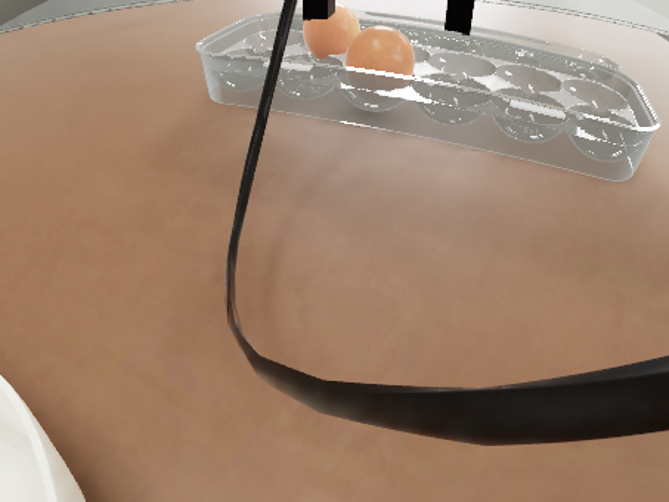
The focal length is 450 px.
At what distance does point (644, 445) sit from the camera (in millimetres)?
112

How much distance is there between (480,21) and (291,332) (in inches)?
17.63

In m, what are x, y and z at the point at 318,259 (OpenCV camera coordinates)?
(-0.006, 0.003, 0.177)

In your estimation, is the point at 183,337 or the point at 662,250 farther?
the point at 662,250

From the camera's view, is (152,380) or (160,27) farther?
(160,27)

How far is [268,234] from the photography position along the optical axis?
0.616 ft

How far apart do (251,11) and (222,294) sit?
1.400 feet

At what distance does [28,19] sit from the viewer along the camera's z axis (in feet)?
1.958

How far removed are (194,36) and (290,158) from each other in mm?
267

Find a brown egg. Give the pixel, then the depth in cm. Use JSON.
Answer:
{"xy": [378, 49], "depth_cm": 22.1}

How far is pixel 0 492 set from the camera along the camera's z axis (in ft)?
0.324

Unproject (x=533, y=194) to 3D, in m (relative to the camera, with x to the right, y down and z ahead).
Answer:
(0.099, -0.027, 0.206)

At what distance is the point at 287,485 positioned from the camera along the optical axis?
11.3 cm

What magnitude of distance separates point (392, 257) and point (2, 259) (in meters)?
0.184

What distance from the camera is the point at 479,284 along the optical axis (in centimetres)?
16.6

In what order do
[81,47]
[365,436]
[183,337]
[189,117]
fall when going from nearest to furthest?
[365,436] < [183,337] < [189,117] < [81,47]

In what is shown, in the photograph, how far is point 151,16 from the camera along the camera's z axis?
0.480 metres

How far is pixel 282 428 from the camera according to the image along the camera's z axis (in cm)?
12.6
